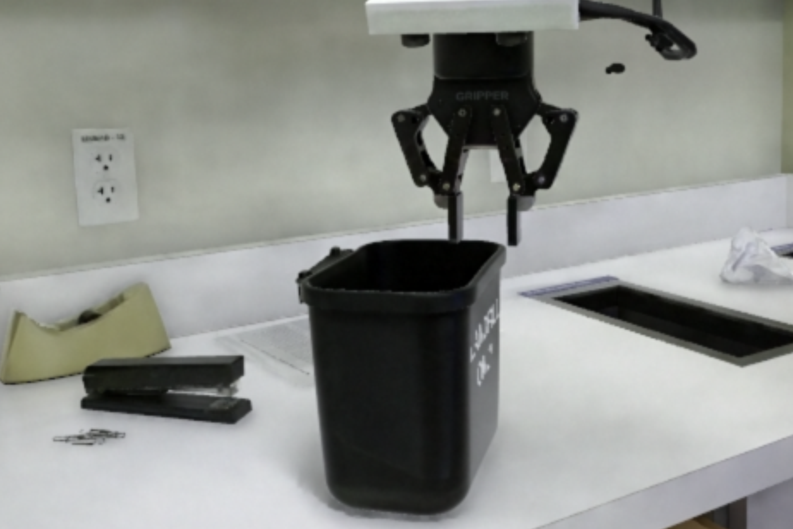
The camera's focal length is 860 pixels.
is the black stapler near 102,389 thinner than 4 inches across
Yep
Tell me the distance from the viewpoint to the black landfill bin near 380,347. Report lengths in inches. Tell me briefly.
Around 23.0 inches.
Work out whether the olive-yellow tape dispenser near 121,325 or the black stapler near 102,389 is the more distant one. Answer in a sentence.
The olive-yellow tape dispenser is further.
